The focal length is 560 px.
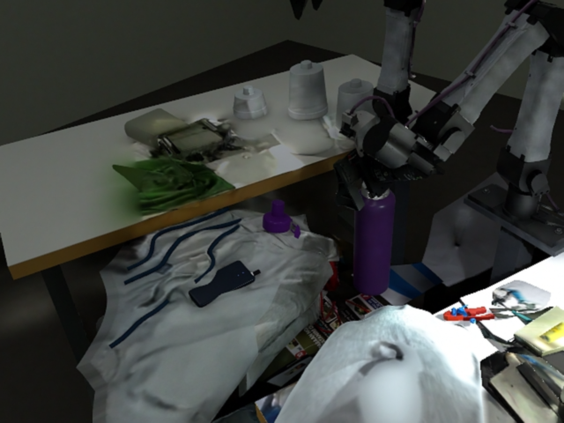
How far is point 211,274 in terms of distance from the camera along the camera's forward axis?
1.21 m

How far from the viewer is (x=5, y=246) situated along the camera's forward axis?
1.23 metres

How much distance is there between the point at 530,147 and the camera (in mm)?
1004

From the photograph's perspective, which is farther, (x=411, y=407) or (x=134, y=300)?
(x=134, y=300)

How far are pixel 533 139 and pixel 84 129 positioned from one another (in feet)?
4.18

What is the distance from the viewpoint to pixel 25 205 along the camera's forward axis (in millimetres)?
1362

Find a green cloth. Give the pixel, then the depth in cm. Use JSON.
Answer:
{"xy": [197, 189], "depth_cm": 135.2}

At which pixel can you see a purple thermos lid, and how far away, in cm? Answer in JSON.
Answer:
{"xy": [284, 220], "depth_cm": 129.1}

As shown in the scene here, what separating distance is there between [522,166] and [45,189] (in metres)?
1.12

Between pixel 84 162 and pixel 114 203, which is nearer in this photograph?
pixel 114 203

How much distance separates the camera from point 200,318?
113.3 centimetres

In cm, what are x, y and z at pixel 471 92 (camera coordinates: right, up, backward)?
(30.5, 19.2, -89.8)

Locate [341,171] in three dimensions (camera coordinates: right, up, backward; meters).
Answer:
(0.106, 0.072, -0.997)

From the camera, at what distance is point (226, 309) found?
3.756ft

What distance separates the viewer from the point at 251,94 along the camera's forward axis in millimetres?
1676

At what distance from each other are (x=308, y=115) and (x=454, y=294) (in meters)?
0.65

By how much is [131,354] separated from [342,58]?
55.01 inches

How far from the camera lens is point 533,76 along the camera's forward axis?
0.96 meters

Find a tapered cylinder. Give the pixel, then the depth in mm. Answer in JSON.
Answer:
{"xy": [310, 93], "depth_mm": 1612}

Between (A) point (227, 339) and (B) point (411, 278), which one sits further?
(B) point (411, 278)
